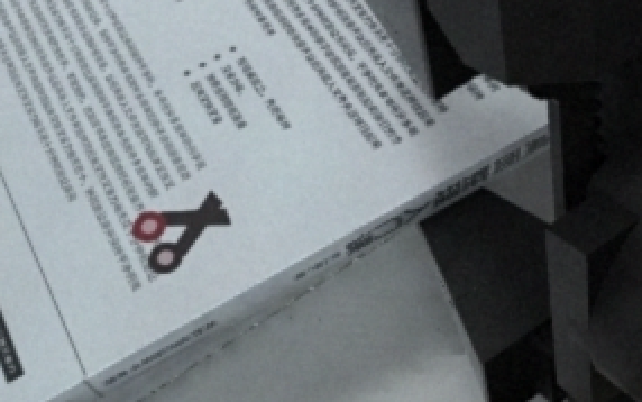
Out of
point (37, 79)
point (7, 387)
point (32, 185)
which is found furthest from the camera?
point (37, 79)

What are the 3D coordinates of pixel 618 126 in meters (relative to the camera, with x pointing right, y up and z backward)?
(0.055, 0.014, -0.158)

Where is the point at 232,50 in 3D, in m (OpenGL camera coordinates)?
(-0.028, 0.048, -0.271)

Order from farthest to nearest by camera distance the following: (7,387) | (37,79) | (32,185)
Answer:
(37,79) > (32,185) > (7,387)

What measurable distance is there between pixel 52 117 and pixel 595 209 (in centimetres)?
17.9

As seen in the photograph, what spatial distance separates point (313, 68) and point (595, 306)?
13.5 centimetres

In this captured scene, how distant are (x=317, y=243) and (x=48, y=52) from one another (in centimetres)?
12.1

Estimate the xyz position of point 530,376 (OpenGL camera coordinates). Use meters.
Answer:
(0.057, -0.048, -0.227)

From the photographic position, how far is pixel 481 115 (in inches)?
9.61

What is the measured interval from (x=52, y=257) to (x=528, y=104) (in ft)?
0.471

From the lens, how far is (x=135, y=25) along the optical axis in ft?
0.926

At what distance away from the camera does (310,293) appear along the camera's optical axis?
308 mm

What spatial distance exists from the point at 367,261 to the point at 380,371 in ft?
0.138

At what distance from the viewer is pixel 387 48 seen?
10.32 inches

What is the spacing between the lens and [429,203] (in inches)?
9.44

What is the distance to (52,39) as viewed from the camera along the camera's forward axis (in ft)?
0.934

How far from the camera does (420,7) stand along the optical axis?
14.6 cm

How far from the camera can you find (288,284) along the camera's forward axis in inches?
9.20

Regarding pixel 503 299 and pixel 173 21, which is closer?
pixel 503 299

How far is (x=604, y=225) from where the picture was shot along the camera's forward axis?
0.148 meters

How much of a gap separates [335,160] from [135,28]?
8.9 cm

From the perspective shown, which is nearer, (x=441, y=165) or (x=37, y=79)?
(x=441, y=165)

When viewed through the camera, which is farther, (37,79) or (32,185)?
(37,79)
